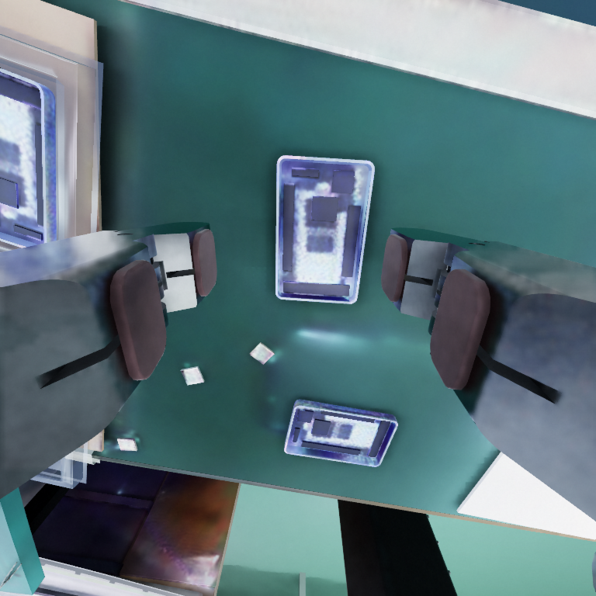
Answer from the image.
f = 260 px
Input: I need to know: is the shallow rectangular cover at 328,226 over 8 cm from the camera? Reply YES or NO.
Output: YES
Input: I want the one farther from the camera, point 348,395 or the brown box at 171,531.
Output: The brown box at 171,531
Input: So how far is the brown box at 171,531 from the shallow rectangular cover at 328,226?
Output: Around 99.2 cm
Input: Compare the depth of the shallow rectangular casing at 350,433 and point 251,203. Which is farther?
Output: The shallow rectangular casing at 350,433
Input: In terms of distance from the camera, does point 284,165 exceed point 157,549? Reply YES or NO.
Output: NO
